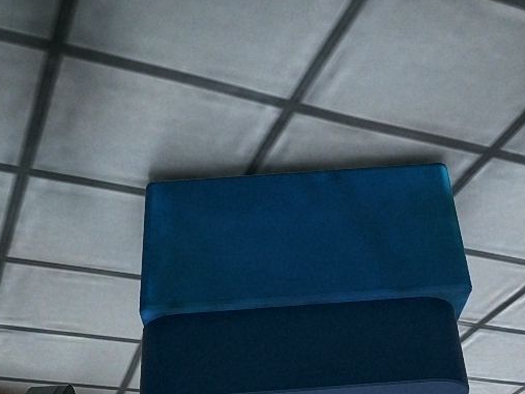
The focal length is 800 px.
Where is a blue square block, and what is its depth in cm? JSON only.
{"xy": [274, 357], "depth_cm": 15.0}
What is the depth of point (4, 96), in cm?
15.1
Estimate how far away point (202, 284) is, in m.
0.157
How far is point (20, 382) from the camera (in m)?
0.262
